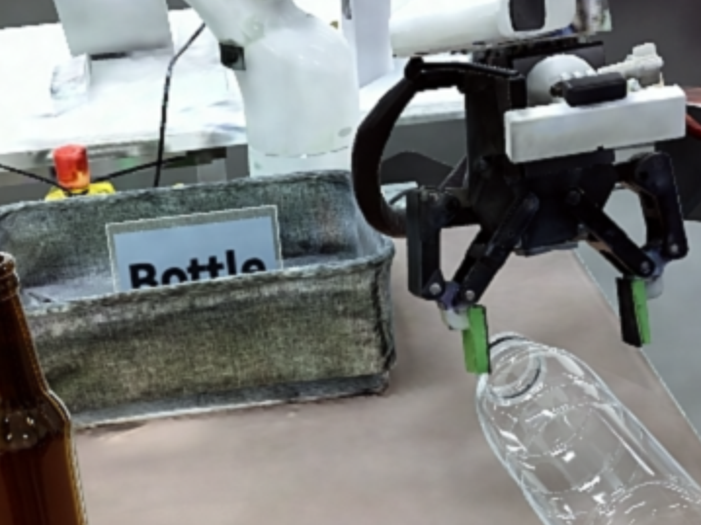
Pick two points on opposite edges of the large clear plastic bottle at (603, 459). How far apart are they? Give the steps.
Real size ~ 7.0 cm
Edges: (540, 517), (642, 425)
Size in the image = sqrt((642 - 540)**2 + (517 - 425)**2) = 137 px
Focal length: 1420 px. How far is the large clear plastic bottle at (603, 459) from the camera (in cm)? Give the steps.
Distance from the camera = focal length * real size / size in the image = 1420 * 7.0 / 137 = 72.6 cm
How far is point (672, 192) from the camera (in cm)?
76.3
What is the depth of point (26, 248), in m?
1.09
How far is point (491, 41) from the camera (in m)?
0.68
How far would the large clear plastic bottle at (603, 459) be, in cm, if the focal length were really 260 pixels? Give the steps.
Distance from the camera = focal length * real size / size in the image = 260 * 7.0 / 137 = 13.3 cm
